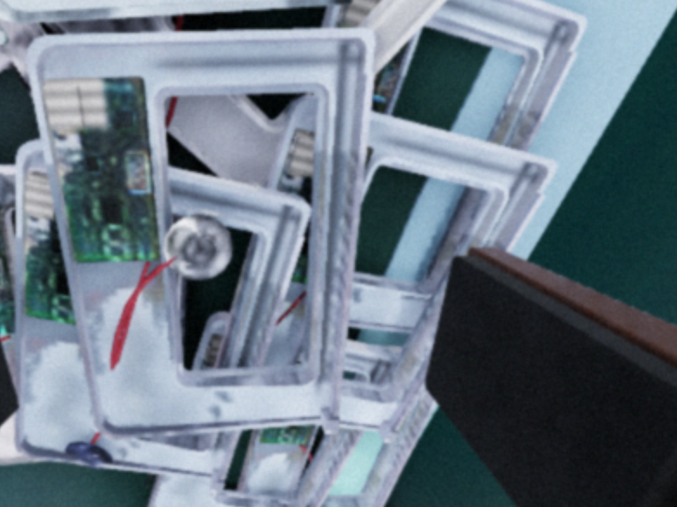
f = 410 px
camera range to the point at (149, 474) = 116 mm.
the point at (109, 281)/the point at (522, 186) closer to camera = The point at (109, 281).
dist the point at (149, 474) to the point at (113, 192) = 94 mm.
distance camera to the point at (452, 405) = 72 mm.
the point at (113, 192) camera depth = 77 mm.
Euclidean distance the point at (522, 186) to the point at (456, 319) = 61 mm.
